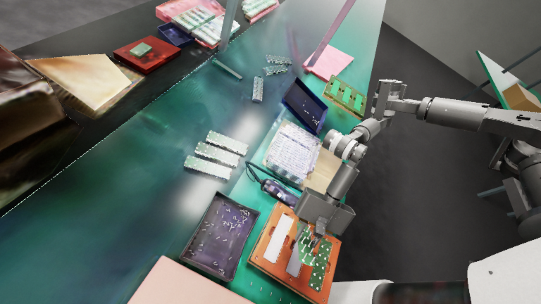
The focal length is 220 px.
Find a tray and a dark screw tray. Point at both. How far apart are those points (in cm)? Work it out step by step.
Tray: at (294, 100), depth ≈ 119.1 cm
Dark screw tray: at (218, 250), depth ≈ 68.0 cm
Gap in the image plane ≈ 65.2 cm
Depth gap = 119.1 - 68.0 = 51.1 cm
Total distance = sqrt(gap in the image plane^2 + depth gap^2) = sqrt(65.2^2 + 51.1^2) = 82.8 cm
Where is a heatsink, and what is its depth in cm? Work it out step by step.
Pixel: (284, 171)
Edges: (267, 161), (302, 181)
Size in pixels = sqrt((302 - 267)^2 + (181 - 161)^2) = 40 px
True size ≈ 16.2 cm
Depth = focal length * true size / size in pixels = 220 * 16.2 / 40 = 89.1 cm
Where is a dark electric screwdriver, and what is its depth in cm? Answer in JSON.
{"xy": [280, 191], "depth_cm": 80.7}
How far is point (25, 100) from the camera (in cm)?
57.4
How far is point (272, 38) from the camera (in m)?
1.443
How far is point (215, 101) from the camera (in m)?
0.983
